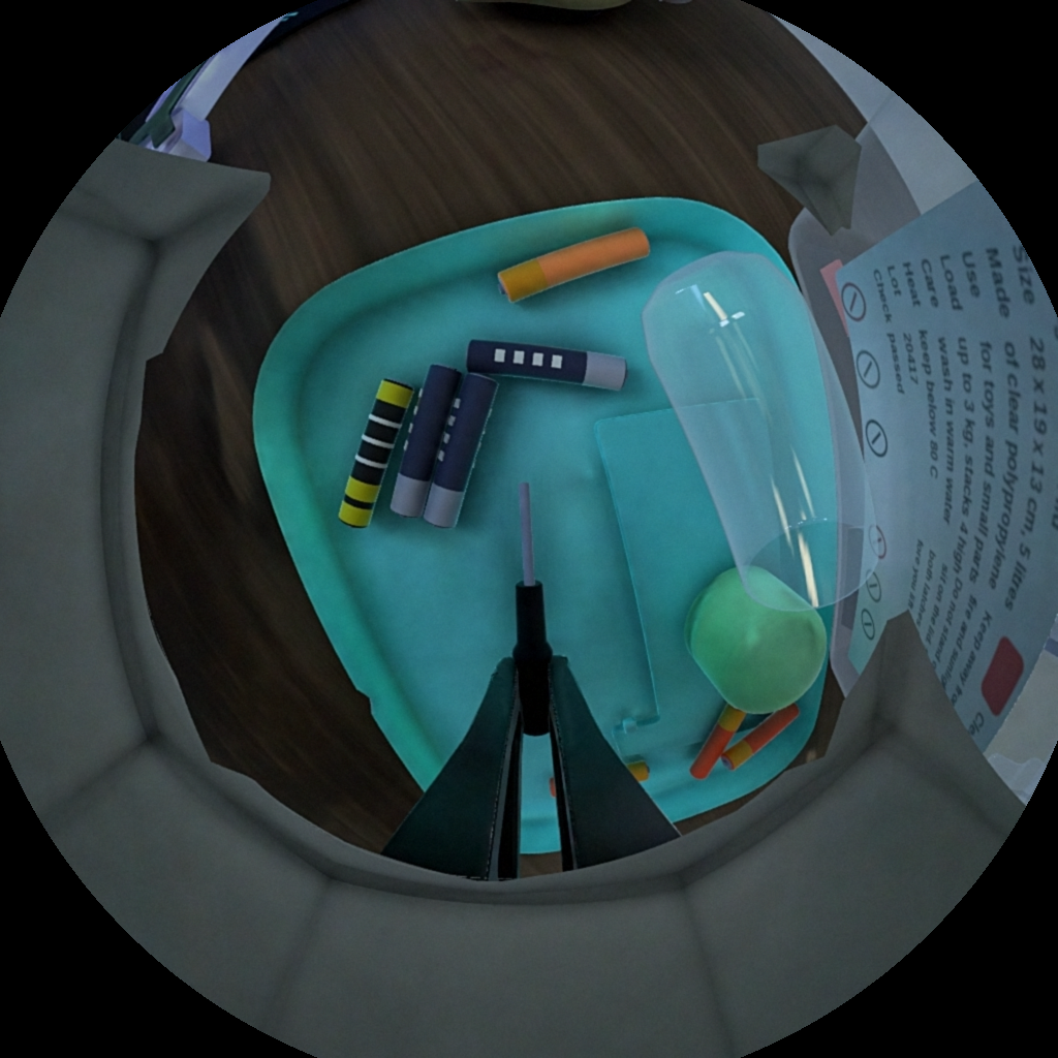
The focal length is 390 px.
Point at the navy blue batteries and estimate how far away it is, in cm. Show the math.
Pixel: (464, 439)
Endpoints: (435, 526), (482, 376)
Size in pixels = √((482 - 435)² + (526 - 376)²) = 157 px
Real size ≈ 4.3 cm
Distance = focal length · real size / size in pixels = 390 · 4.3 / 157 = 10.7 cm
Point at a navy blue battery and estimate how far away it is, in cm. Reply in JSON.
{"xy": [408, 505], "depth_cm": 10.6}
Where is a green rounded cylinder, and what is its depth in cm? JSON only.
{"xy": [757, 645], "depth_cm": 9.1}
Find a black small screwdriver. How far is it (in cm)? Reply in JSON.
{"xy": [535, 673], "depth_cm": 9.5}
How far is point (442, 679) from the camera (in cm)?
13.4
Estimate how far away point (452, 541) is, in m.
0.119
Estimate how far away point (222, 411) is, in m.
0.106
